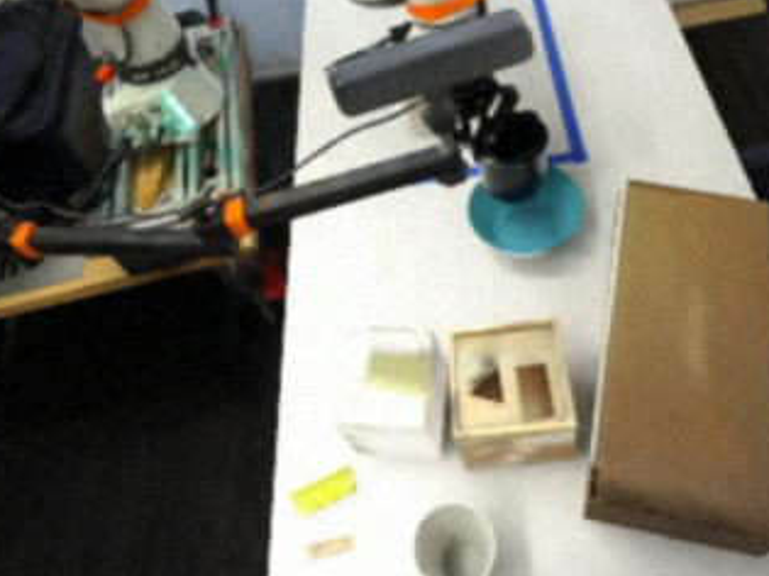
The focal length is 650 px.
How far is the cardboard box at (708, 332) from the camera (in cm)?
80.9
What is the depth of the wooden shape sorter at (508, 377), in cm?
82.5
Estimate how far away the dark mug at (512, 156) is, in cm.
88.6
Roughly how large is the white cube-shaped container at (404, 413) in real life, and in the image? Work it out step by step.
Actual size: about 17.3 cm
Edges: (386, 456), (392, 327)
Size in the image = sqrt((392 - 386)^2 + (456 - 327)^2) = 129 px
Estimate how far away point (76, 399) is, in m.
1.640
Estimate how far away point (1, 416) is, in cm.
164.2
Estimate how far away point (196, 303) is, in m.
1.753
